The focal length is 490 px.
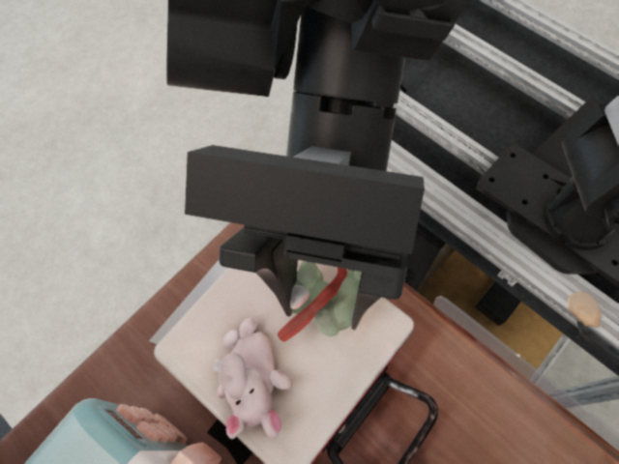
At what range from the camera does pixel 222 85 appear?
235mm

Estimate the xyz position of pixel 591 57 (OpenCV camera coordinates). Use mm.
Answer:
(357, -221, 618)

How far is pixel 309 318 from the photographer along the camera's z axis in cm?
33.8

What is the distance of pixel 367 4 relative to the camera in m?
0.191

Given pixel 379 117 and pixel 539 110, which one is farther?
pixel 539 110

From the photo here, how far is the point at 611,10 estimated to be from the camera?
59.85 inches

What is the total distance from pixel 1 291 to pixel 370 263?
1263 mm

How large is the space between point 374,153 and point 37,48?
5.406 ft

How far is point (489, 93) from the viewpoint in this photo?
0.631 m

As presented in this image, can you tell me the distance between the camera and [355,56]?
0.231 m

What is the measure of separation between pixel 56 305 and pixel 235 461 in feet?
3.063

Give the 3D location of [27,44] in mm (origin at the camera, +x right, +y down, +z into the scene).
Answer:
(-890, -591, 1539)

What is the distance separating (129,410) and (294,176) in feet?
0.887

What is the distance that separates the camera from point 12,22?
5.187 ft

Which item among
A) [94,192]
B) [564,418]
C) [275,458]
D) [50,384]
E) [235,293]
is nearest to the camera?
[275,458]

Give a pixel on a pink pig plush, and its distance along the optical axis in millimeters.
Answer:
[243, 375], 332 millimeters

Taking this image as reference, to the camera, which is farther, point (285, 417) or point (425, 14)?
point (285, 417)

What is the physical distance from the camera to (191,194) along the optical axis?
0.191 metres
